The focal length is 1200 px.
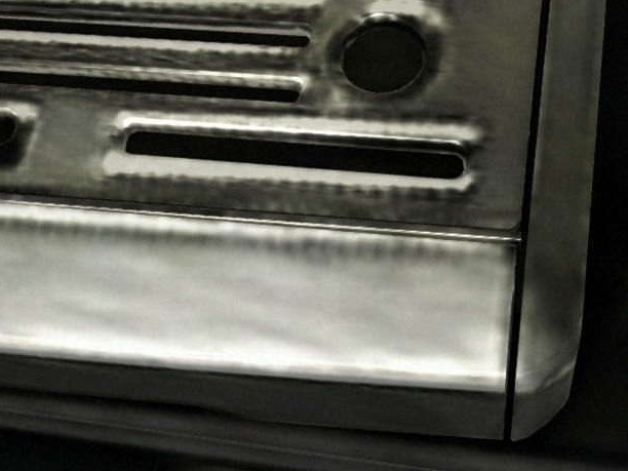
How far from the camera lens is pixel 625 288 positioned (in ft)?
0.86

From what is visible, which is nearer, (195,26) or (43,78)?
(195,26)

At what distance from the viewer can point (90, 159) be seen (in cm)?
23.4

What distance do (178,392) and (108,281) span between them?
0.096 feet

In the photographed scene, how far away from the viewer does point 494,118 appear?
9.01 inches

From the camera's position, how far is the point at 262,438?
10.02 inches

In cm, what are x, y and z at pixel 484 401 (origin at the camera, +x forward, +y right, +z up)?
(22.0, 3.1, -3.0)

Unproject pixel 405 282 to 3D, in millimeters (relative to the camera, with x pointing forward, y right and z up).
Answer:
(215, 16, -8)

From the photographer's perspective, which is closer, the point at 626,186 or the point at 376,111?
the point at 376,111

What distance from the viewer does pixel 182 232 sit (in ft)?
0.73

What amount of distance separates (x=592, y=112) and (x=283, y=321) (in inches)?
2.79

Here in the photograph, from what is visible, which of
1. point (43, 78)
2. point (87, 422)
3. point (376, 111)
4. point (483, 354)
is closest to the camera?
point (483, 354)

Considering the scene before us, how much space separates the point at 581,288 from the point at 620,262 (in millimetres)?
52

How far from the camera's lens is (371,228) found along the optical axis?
21.9 cm

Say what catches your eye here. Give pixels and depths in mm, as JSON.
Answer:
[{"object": "silver espresso machine", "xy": [70, 326], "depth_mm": 222}]

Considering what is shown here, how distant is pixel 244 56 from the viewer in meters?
0.24

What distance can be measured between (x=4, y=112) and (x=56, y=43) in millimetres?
18

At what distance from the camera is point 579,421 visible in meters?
0.25
